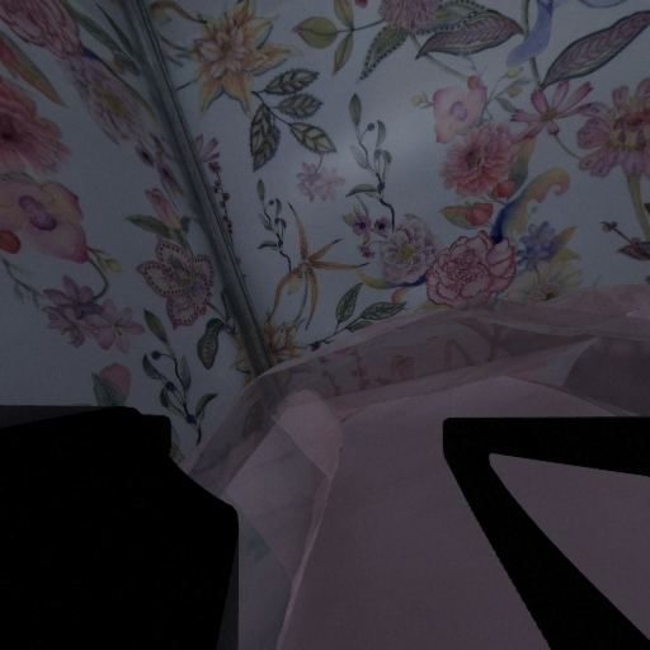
pixel column 179, row 424 depth (from camera):
35.8 centimeters
front-most of pixel column 80, row 295, pixel column 561, row 22:
pixel column 80, row 295
pixel column 144, row 170 depth value:
42.4 centimeters
